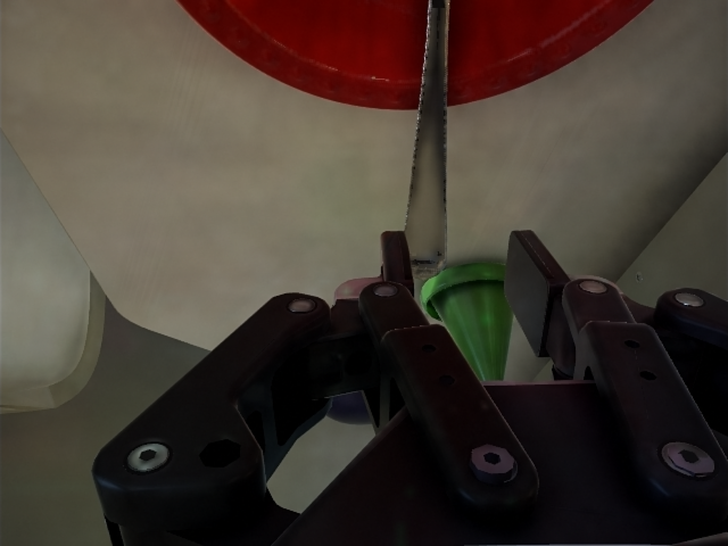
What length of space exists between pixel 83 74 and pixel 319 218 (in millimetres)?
134

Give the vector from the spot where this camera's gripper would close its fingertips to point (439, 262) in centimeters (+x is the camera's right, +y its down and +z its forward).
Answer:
(0.0, 0.0, 3.3)

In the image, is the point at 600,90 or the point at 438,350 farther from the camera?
the point at 600,90

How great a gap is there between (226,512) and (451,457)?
31 millimetres

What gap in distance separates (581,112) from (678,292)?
0.155 m

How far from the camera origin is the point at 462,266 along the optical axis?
14.23 inches

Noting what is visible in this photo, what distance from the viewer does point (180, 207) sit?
1.006ft

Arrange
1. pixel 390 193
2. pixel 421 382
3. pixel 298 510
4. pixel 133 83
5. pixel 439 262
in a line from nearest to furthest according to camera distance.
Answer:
pixel 421 382 < pixel 439 262 < pixel 133 83 < pixel 390 193 < pixel 298 510

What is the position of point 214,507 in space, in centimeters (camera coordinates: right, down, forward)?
(-2.0, 3.2, 7.8)

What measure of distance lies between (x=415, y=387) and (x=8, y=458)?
1.966 feet

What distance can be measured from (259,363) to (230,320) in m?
0.331

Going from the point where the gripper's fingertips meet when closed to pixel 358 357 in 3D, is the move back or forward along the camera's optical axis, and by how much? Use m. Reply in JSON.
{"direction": "back", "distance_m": 0.049}

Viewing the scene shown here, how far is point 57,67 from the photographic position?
0.747 feet

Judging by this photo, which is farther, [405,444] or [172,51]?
[172,51]

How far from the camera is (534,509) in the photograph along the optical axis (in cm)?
7.3

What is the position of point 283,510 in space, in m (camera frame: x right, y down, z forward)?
(-0.012, 0.034, 0.083)

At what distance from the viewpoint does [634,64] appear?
0.234 meters

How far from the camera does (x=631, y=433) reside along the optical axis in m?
0.079

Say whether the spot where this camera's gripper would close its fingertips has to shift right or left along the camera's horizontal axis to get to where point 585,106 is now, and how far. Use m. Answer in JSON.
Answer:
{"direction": "right", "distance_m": 0.071}

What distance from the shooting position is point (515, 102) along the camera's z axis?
0.822 ft

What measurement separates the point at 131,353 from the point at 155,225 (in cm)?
34.4

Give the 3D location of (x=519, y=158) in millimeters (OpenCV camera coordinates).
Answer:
(76, -56, 281)

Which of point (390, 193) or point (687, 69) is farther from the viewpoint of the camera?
point (390, 193)

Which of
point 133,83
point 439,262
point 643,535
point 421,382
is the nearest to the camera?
point 643,535

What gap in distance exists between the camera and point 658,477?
7.2 cm

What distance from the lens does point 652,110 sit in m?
0.257

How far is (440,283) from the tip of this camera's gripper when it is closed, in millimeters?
194
